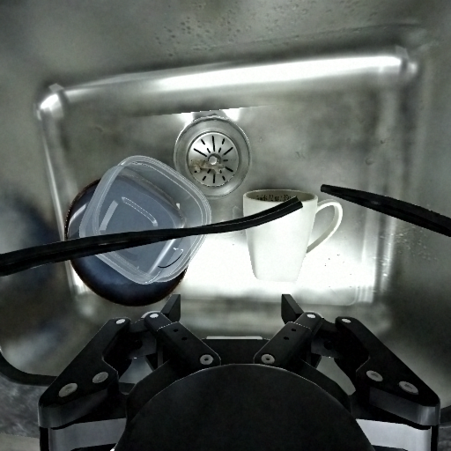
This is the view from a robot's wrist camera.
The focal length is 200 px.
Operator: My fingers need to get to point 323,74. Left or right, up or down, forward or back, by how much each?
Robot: The end effector reaches point 323,74 with its fingertips after moving 123 mm to the right, 260 mm up and 89 mm forward.
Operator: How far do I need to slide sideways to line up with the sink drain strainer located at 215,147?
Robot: To line the gripper up with the sink drain strainer located at 215,147, it needs to move 21 mm to the left.
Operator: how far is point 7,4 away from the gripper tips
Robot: The distance from the fingertips to point 7,4 is 331 mm.
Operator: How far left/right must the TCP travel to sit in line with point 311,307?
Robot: The left/right gap between the gripper fingers and point 311,307 measures 137 mm to the right.
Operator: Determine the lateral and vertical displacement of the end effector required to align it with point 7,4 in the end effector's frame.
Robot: In the gripper frame, pointing the fingers straight at point 7,4 calls for a shift of 199 mm to the left and 264 mm up.
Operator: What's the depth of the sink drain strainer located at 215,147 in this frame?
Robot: The sink drain strainer located at 215,147 sits 328 mm from the camera.
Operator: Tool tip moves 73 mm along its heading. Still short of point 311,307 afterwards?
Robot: Yep
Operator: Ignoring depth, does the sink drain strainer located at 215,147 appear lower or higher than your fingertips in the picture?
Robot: The sink drain strainer located at 215,147 is higher in the picture.
